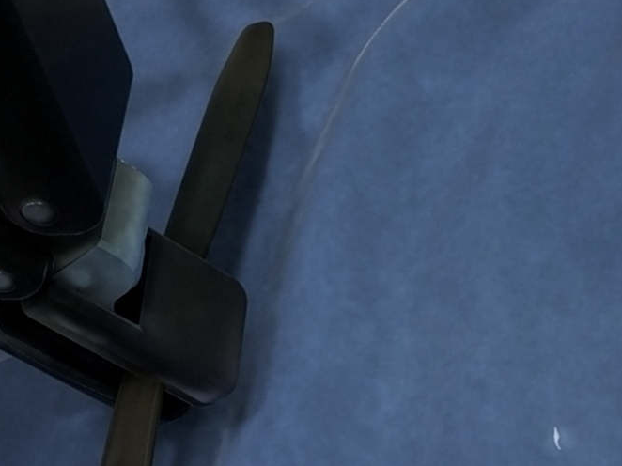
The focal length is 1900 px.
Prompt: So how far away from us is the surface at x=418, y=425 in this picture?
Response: 0.299 meters

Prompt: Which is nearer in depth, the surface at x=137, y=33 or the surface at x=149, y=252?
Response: the surface at x=149, y=252

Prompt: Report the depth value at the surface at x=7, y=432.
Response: 0.337 meters

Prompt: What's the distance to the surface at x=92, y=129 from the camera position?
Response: 0.249 meters

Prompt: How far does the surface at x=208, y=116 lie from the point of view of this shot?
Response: 0.334 meters

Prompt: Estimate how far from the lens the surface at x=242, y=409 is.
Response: 0.310 meters

